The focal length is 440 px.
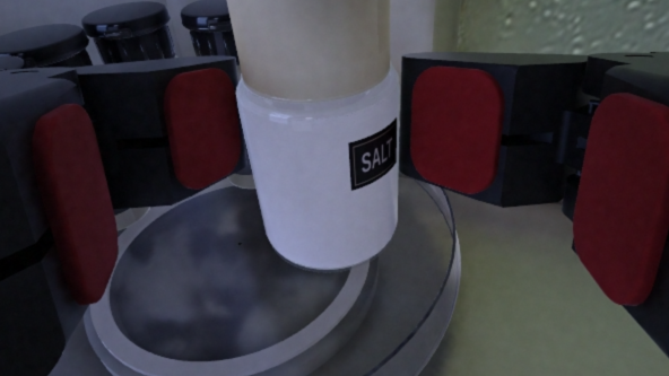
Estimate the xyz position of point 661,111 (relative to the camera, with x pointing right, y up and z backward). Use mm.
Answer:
(48, 11, -63)

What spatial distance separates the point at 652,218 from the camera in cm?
6.4

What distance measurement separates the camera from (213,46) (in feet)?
0.687

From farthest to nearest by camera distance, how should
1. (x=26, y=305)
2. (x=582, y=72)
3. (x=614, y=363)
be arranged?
(x=614, y=363), (x=582, y=72), (x=26, y=305)

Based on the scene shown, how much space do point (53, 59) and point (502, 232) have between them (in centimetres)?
23.2

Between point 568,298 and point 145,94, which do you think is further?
point 568,298

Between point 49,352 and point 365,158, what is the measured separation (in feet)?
0.298

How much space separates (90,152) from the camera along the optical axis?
85mm

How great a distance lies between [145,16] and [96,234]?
0.160 m

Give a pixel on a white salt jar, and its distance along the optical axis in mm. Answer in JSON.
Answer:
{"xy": [348, 155], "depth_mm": 130}

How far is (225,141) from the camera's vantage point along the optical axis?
141 mm

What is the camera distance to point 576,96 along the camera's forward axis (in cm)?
11.0

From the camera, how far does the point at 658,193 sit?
2.47 inches

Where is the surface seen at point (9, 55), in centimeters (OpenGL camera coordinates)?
(-12.8, 5.2, -17.3)

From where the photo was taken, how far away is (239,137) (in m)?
0.147

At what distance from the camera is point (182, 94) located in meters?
0.121

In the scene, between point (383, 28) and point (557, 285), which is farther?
point (557, 285)
